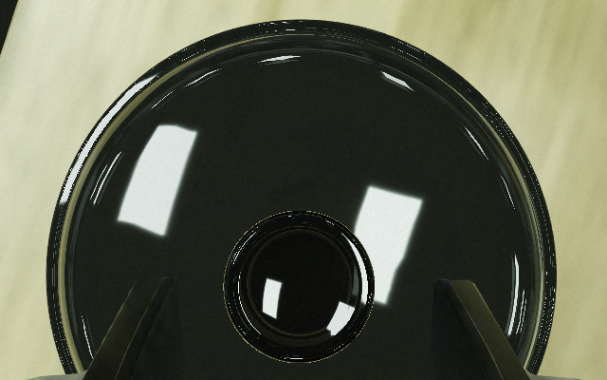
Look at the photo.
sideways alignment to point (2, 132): Left: 0.113m.
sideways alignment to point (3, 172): Left: 0.112m.
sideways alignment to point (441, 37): Right: 0.051m.
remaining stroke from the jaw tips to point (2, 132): 0.129m.
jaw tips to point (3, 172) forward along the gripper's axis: 0.124m.
